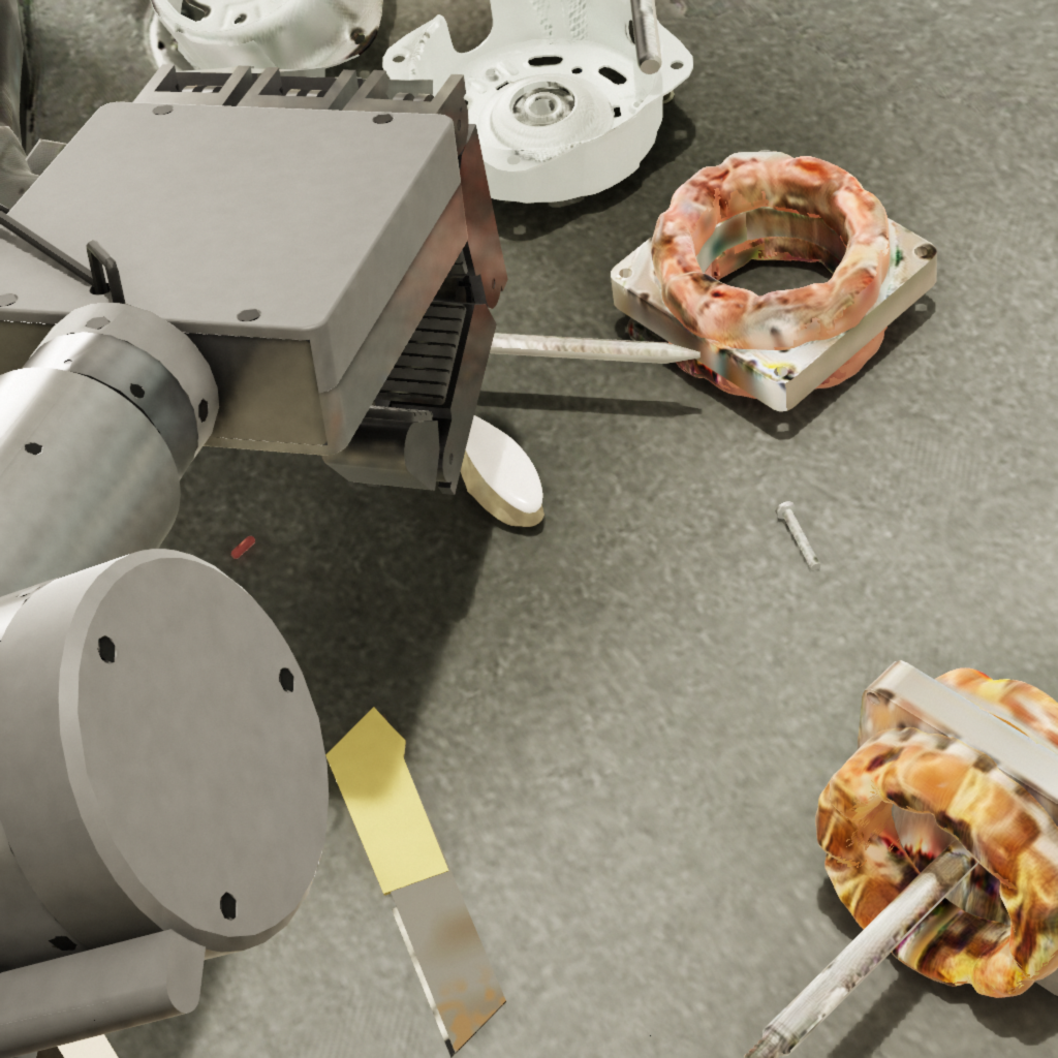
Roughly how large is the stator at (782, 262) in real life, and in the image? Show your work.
Actual size ≈ 7.5 cm
Edges: (688, 373), (855, 178)
Apparent size = √((855 - 688)² + (373 - 178)²) = 257 px
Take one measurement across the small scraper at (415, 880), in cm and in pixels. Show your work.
Actual size ≈ 1.8 cm
Edges: (383, 894), (449, 866)
Apparent size = √((449 - 383)² + (894 - 866)²) = 72 px
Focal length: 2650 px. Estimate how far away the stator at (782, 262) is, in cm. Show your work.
Depth = focal length · actual size / apparent size = 2650 · 7.5 / 257 = 77.3 cm
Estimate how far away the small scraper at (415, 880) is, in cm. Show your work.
Depth = focal length · actual size / apparent size = 2650 · 1.8 / 72 = 66.2 cm
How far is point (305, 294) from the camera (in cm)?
58.5
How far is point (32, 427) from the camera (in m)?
0.537
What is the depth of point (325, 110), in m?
0.660
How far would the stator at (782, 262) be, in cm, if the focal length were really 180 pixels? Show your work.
Depth = focal length · actual size / apparent size = 180 · 7.5 / 257 = 5.3 cm
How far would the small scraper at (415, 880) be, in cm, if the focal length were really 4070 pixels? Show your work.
Depth = focal length · actual size / apparent size = 4070 · 1.8 / 72 = 101.8 cm
